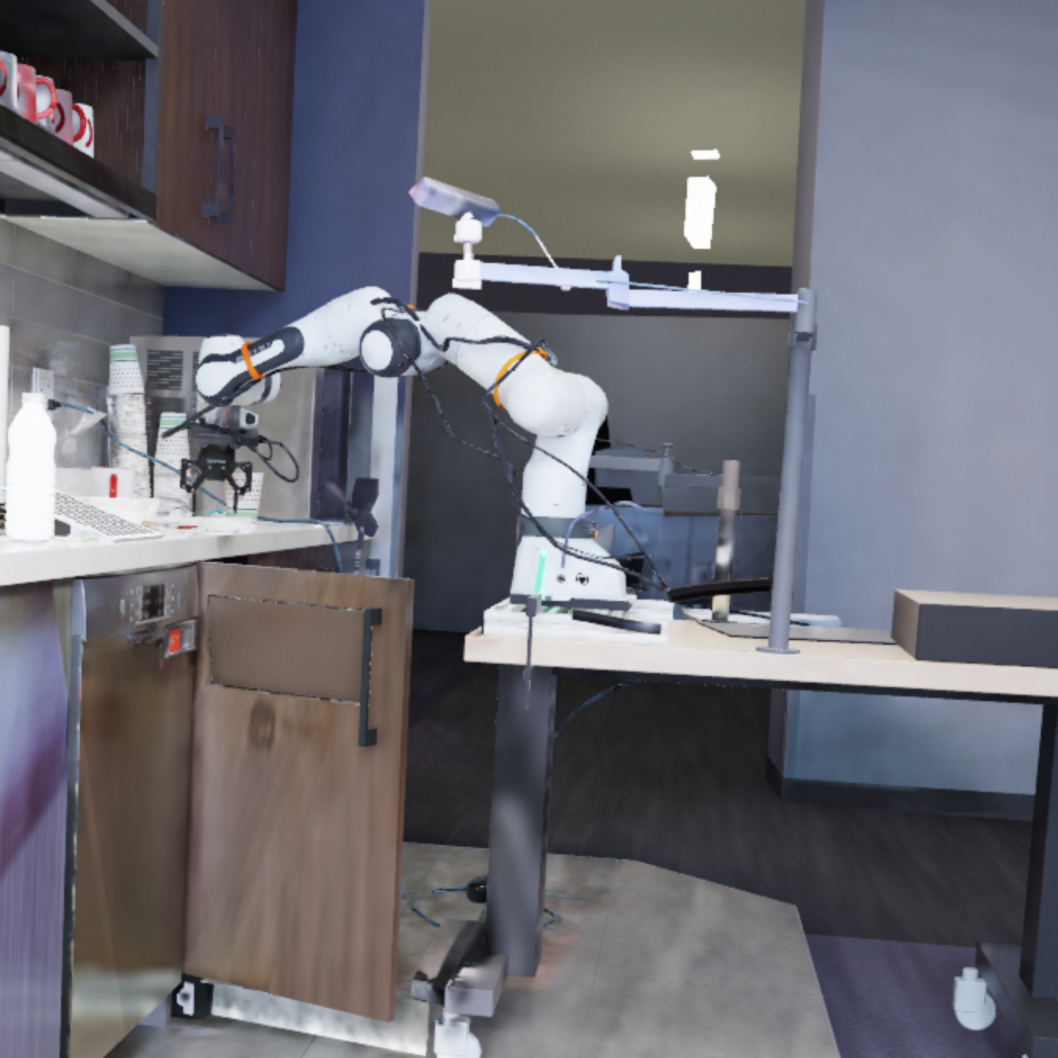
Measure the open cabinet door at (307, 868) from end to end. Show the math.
Physical size: about 82.6 cm
Opposite edges: (304, 1032), (315, 571)
Apparent size = sqrt((315 - 304)^2 + (1032 - 571)^2) = 461 px
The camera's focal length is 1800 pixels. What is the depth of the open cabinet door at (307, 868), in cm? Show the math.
Depth = focal length * physical size / apparent size = 1800 * 82.6 / 461 = 322.5 cm
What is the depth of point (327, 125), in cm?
473.7
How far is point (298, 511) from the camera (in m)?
4.364
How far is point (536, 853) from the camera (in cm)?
316.4
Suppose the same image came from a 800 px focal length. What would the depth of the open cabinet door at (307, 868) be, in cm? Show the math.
Depth = focal length * physical size / apparent size = 800 * 82.6 / 461 = 143.3 cm
